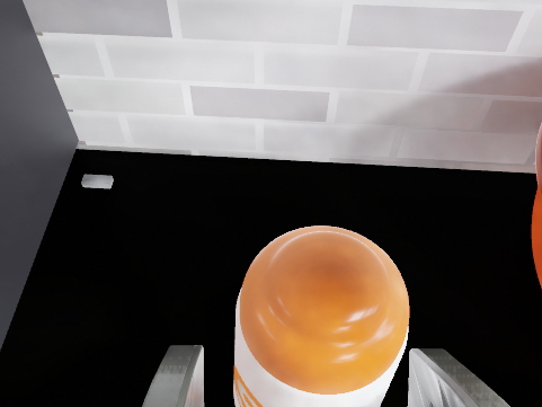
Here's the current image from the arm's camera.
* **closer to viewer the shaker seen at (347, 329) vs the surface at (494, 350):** The shaker seen at (347, 329).
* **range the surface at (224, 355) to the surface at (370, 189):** 73 mm.
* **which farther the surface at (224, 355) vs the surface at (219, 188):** The surface at (219, 188).
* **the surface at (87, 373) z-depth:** 127 mm.
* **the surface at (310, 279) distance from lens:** 77 mm.
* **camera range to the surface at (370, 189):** 167 mm.
